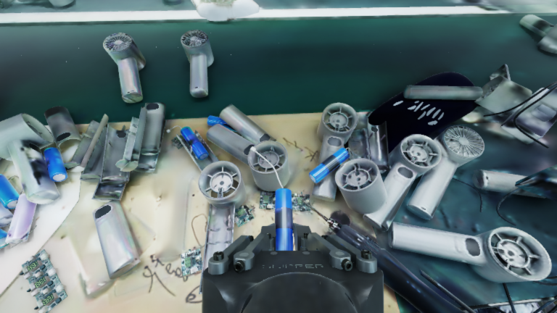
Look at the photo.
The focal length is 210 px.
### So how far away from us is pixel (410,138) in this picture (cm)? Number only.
31.9

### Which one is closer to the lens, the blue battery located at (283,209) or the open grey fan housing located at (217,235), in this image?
blue battery

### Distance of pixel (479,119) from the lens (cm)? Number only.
41.1

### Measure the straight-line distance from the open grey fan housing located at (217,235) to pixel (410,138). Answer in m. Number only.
0.309

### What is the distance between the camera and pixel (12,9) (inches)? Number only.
22.6

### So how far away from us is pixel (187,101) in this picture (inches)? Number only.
16.7

